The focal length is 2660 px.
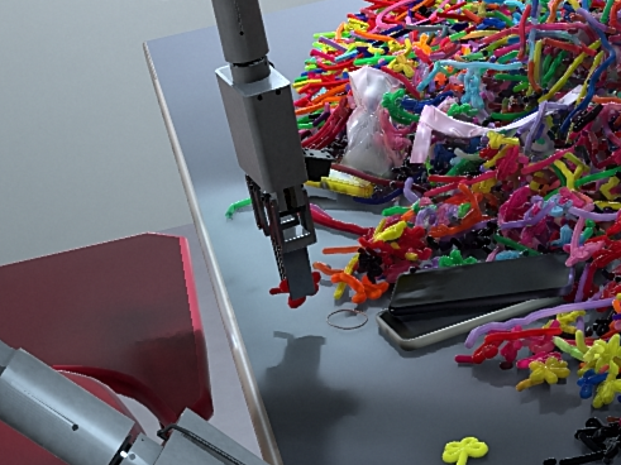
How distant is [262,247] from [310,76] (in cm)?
40.7

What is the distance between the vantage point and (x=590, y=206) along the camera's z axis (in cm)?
238.8

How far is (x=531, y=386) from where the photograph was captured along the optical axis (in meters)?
2.226

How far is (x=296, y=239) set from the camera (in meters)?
2.365

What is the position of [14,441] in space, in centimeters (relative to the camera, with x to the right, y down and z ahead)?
(-34.2, 24.2, 306.8)

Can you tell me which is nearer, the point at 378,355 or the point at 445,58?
the point at 378,355

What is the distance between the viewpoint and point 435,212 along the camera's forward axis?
8.317ft

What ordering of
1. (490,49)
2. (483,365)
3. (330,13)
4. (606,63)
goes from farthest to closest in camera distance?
(330,13), (490,49), (606,63), (483,365)

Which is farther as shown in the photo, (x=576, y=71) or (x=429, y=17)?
(x=429, y=17)

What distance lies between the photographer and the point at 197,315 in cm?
342.7

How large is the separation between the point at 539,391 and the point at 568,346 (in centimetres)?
5.8

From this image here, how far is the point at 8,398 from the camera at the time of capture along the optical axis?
1.462 meters

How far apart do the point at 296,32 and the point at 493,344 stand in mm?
1056

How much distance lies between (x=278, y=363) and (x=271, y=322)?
0.092 metres

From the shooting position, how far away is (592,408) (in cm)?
216.5

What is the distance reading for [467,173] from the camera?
8.443ft

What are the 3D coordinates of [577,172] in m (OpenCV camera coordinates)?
(0.253, -0.057, 2.522)
